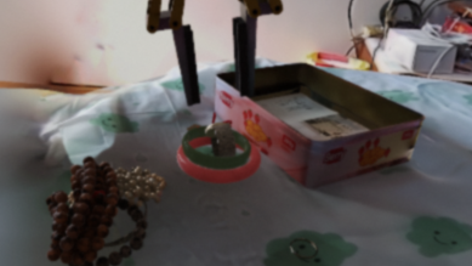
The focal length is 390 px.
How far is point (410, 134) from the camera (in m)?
0.40
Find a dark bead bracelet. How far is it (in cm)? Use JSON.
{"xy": [140, 235], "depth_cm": 28.6}
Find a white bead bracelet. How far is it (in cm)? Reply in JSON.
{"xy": [136, 182], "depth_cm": 32.3}
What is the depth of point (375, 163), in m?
0.40
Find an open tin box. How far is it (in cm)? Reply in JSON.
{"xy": [371, 156], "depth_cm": 38.9}
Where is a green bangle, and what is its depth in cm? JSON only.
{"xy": [188, 136], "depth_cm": 40.1}
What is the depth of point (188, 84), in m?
0.34
